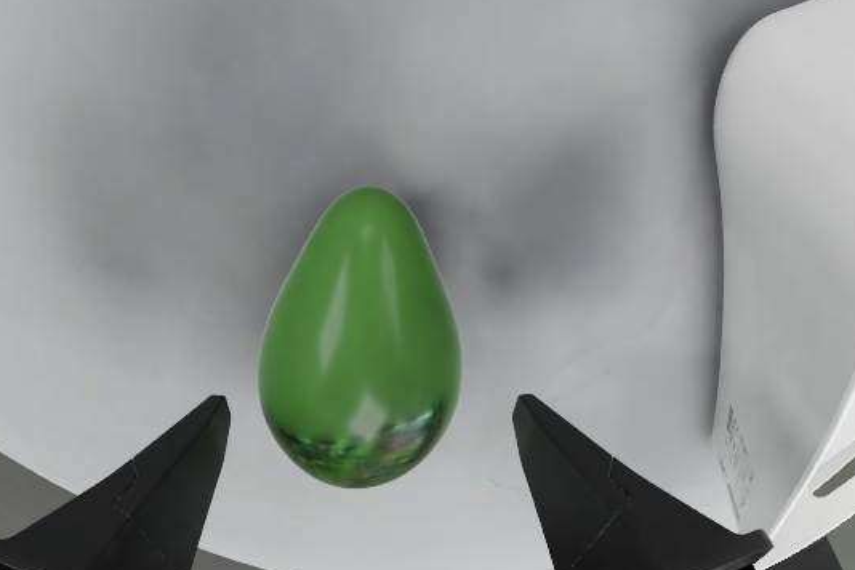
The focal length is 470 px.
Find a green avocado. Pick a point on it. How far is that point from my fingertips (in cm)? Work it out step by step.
Where the fingertips would meet: pixel (372, 407), depth ≈ 12.5 cm
Green avocado: pixel (393, 333), depth ≈ 10.4 cm
Forward = object depth - fingertip depth = 10.4 - 12.5 = -2.1 cm
Right of the fingertips ≈ 0.4 cm
Down from the fingertips ≈ -2.5 cm
Distance = sqrt(forward^2 + right^2 + down^2) = sqrt((-2.1)^2 + 0.4^2 + (-2.5)^2) = 3.3 cm
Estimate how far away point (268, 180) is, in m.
0.14
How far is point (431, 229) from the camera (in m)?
0.14
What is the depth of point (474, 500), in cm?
23.3
